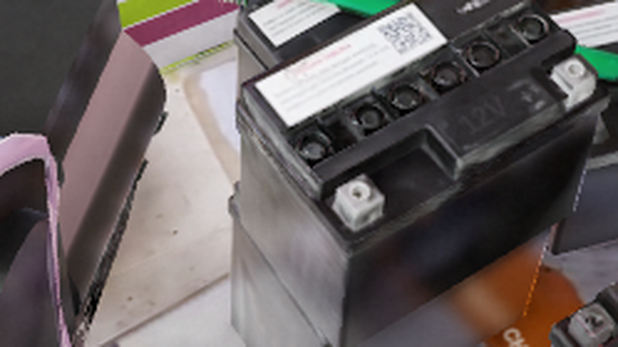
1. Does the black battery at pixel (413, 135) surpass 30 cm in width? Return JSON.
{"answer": false}
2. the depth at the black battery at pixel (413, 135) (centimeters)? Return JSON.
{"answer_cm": 55.4}
